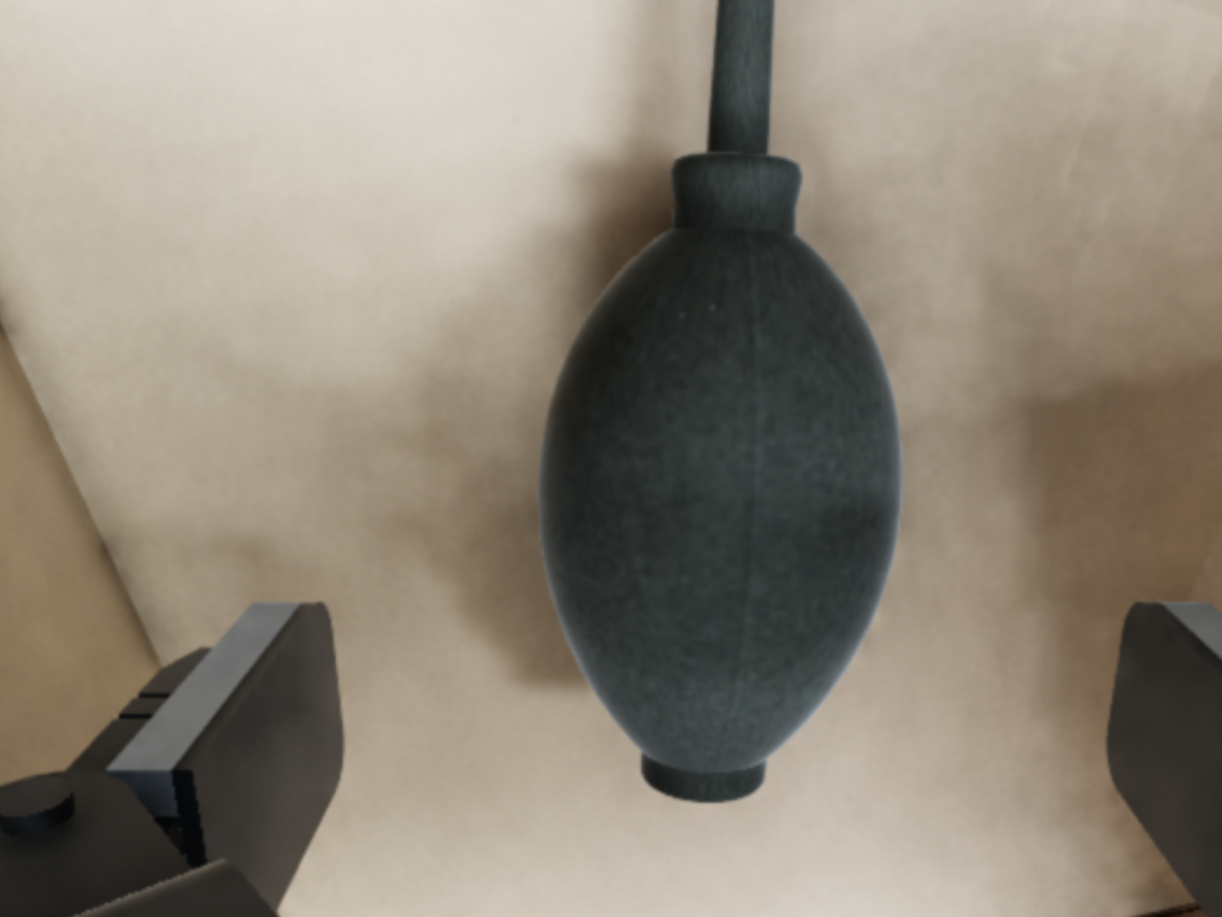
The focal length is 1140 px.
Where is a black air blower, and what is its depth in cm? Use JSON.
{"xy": [700, 348], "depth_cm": 14.4}
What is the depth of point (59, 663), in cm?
18.1
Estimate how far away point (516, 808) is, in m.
0.222
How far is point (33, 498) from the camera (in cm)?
18.6
